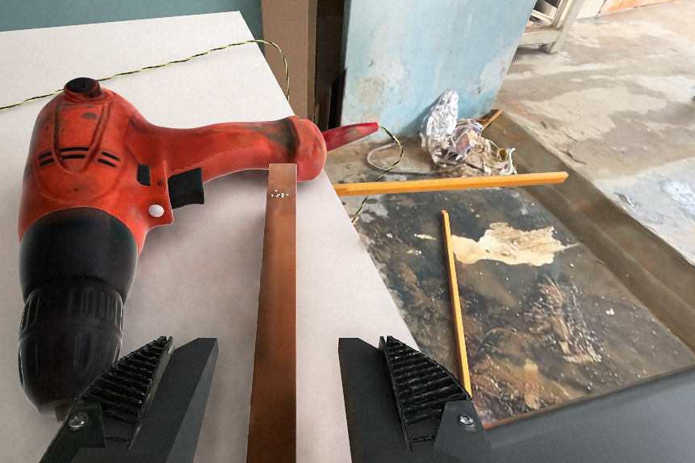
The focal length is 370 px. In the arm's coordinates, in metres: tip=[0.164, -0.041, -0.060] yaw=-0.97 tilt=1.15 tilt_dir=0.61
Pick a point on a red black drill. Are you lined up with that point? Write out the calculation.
Red black drill: at (81, 272)
Spot straight below the gripper: (280, 362)
Error right in the picture ≈ -0.094 m
Error up in the picture ≈ 0.023 m
Picture right, in the arm's axes = (cos(yaw), sin(yaw)) = (cos(-0.97), sin(-0.97)) = (0.565, -0.825)
Picture up, in the arm's axes = (-sin(yaw), cos(yaw)) = (0.825, 0.565)
Move = error right * picture right + error up * picture up = -0.094 * (0.565, -0.825) + 0.023 * (0.825, 0.565) = (-0.034, 0.091) m
Goal = tip + move = (0.164, -0.041) + (-0.034, 0.091) = (0.130, 0.050) m
Distance to move = sqrt((-0.034)^2 + 0.091^2) = 0.097 m
Lined up (within 0.02 m)? 0.097 >= 0.02, so no
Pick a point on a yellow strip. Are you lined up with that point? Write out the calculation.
Yellow strip: at (362, 189)
Spot straight below the gripper: (280, 362)
Error right in the picture ≈ 0.071 m
Error up in the picture ≈ 0.201 m
Picture right, in the arm's axes = (cos(yaw), sin(yaw)) = (cos(-0.97), sin(-0.97)) = (0.565, -0.825)
Picture up, in the arm's axes = (-sin(yaw), cos(yaw)) = (0.825, 0.565)
Move = error right * picture right + error up * picture up = 0.071 * (0.565, -0.825) + 0.201 * (0.825, 0.565) = (0.206, 0.055) m
Goal = tip + move = (0.164, -0.041) + (0.206, 0.055) = (0.370, 0.014) m
Distance to move = sqrt(0.206^2 + 0.055^2) = 0.213 m
Lined up (within 0.02 m)? 0.213 >= 0.02, so no
